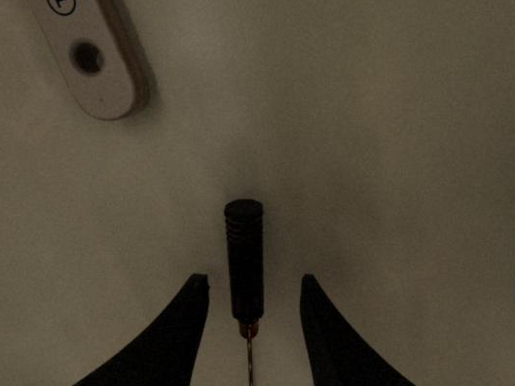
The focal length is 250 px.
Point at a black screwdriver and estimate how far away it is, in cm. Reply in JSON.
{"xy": [248, 295], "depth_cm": 12.7}
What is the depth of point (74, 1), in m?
0.084
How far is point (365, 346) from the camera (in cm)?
8.3
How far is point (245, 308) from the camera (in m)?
0.131
